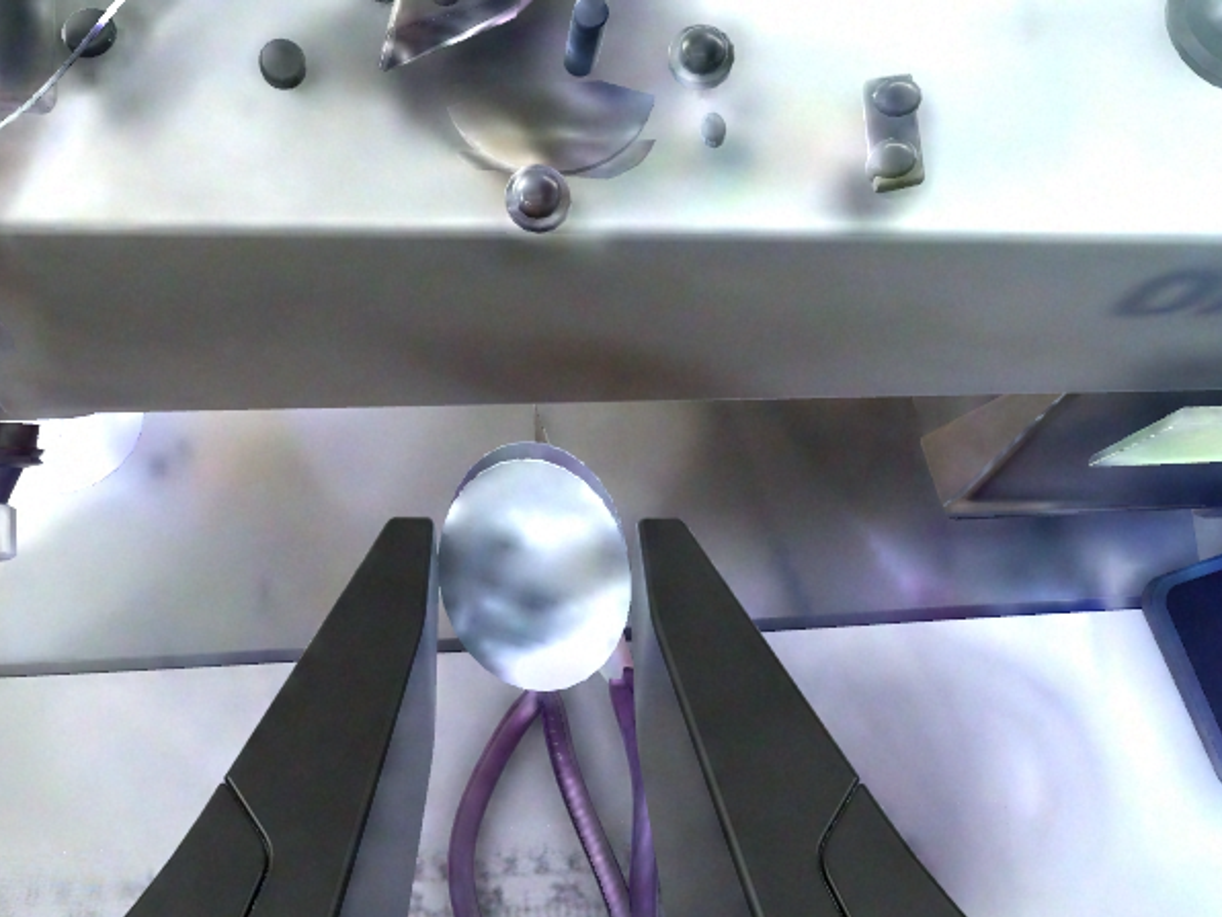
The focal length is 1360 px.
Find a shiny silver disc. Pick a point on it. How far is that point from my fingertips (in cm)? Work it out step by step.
Where the fingertips would meet: pixel (515, 555), depth: about 12.7 cm
Shiny silver disc: pixel (509, 591), depth: about 12.3 cm
Forward = object depth - fingertip depth = 12.3 - 12.7 = -0.4 cm
Right of the fingertips: about -0.1 cm
Down from the fingertips: about 0.3 cm
Straight-line distance = sqrt(forward^2 + right^2 + down^2) = sqrt((-0.4)^2 + (-0.1)^2 + 0.3^2) = 0.5 cm
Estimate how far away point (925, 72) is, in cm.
24.6
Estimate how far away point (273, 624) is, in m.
0.45
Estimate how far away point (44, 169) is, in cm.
24.0
